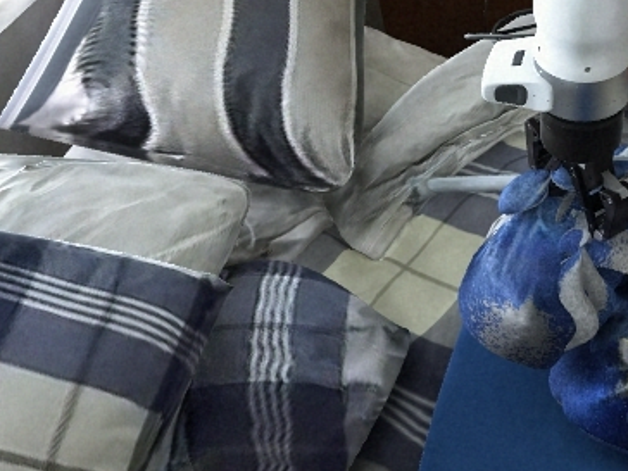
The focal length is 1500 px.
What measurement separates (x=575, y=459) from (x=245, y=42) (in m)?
0.658

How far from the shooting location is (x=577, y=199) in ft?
4.781

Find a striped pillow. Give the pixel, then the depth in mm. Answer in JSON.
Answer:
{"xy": [275, 59], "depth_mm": 1826}

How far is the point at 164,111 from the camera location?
1.805 m

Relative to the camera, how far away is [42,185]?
5.794 ft

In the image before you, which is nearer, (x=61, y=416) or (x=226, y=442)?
(x=61, y=416)

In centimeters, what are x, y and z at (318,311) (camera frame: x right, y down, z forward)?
(0.5, 8.3, 164.2)

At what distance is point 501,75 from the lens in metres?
1.319

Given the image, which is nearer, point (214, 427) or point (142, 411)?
point (142, 411)

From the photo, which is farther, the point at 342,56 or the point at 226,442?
the point at 342,56

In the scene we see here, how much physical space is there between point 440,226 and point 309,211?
6.54 inches

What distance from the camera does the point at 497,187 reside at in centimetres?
184.9

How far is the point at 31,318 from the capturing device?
1424 millimetres

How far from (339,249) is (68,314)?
1.526ft

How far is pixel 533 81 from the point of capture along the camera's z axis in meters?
1.297

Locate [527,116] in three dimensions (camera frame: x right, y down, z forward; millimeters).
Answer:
(273, -153, 1923)

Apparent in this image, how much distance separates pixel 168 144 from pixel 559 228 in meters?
0.557

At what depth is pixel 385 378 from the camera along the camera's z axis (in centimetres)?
161.7
